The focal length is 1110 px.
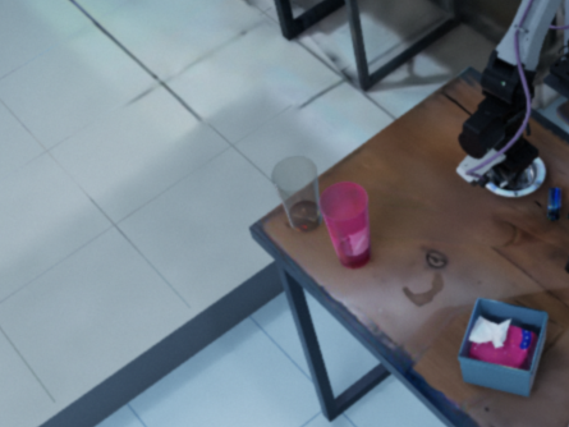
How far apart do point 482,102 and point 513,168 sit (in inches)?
5.50

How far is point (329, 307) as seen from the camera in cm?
198.0

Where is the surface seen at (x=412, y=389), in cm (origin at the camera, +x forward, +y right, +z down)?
(185.4, 21.5, 29.5)

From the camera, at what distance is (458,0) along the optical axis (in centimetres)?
316.2

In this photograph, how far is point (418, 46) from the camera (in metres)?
3.172

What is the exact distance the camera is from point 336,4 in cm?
335.4

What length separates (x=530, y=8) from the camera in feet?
5.917

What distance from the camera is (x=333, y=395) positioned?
101.60 inches

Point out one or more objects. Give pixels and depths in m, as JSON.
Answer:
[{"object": "blue lighter", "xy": [553, 210], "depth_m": 1.999}, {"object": "clear cup", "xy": [302, 193], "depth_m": 1.980}, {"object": "pink plastic cup", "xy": [342, 205], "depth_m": 1.972}, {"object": "white tissue", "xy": [481, 333], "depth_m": 1.791}, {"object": "blue-gray box", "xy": [514, 385], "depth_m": 1.771}]

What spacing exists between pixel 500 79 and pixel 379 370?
1.042m

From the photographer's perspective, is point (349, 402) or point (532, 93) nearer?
point (532, 93)

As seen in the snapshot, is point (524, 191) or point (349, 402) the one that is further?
point (349, 402)

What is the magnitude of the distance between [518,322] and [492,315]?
0.044 metres

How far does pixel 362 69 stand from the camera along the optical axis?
3.066 metres

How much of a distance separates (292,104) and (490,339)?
4.942 ft

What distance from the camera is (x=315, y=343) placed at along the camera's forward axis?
94.42 inches

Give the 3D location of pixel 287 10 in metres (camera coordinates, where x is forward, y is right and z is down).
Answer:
(3.242, 0.008, -0.592)

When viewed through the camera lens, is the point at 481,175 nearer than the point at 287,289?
Yes
